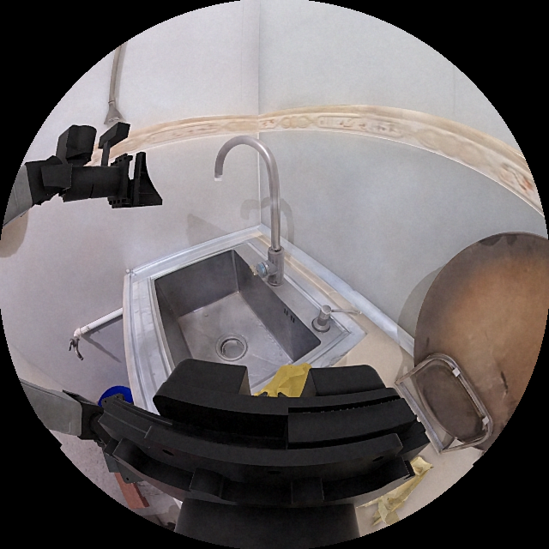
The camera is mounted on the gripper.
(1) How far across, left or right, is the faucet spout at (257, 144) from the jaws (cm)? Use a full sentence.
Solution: The TCP must translate sideways to align with the faucet spout, by 3.8 centimeters left.
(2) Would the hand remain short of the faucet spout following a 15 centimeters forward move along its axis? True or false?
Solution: true
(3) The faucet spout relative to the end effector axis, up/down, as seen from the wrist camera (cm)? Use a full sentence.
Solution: In the eye-in-hand camera, the up/down gap between the gripper's aim and the faucet spout is 31.5 centimeters up.
